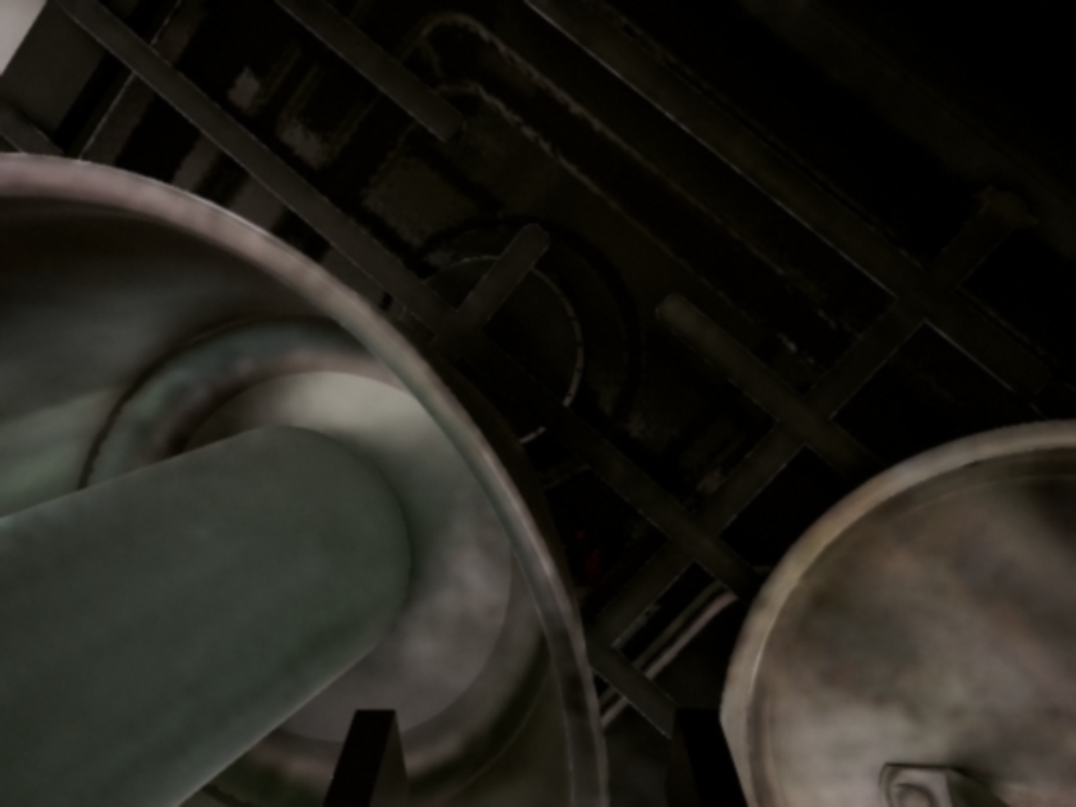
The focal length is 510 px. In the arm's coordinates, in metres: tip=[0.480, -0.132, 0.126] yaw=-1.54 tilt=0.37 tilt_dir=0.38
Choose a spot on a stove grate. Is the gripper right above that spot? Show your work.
Stove grate: at (886, 74)
Spot straight below the gripper: (562, 601)
Gap right in the picture ~ 0.095 m
Gap up in the picture ~ 0.154 m
Picture right, in the arm's axes = (cos(yaw), sin(yaw)) = (cos(-1.54), sin(-1.54)) = (0.031, -1.000)
Picture up, in the arm's axes = (-sin(yaw), cos(yaw)) = (1.000, 0.031)
Move = gap right * picture right + gap up * picture up = 0.095 * (0.031, -1.000) + 0.154 * (1.000, 0.031) = (0.157, -0.090) m
Target = tip + move = (0.480, -0.132) + (0.157, -0.090) = (0.637, -0.222) m
Distance to move = sqrt(0.157**2 + (-0.090)**2) = 0.181 m
Lined up (within 0.02 m)? 0.181 >= 0.02, so no
